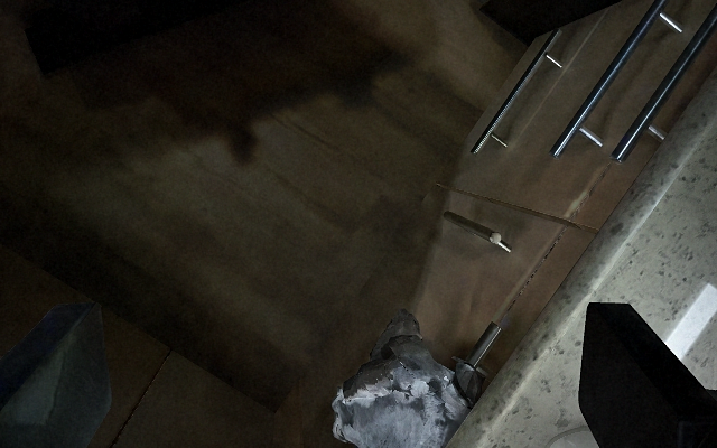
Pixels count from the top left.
Input: Range to the surface at 484,178?
Output: 37.1 in.
Input: i need the depth for the surface at 530,171
Output: 31.0 in.
Input: Depth-wise, the surface at 18,348 or the surface at 497,376: which comes first?
Output: The surface at 18,348.
Input: Which is further off, the surface at 618,93 or the surface at 533,298?
Output: The surface at 618,93.
Input: What's the range from the camera to the surface at 361,178?
Output: 50.8 in.
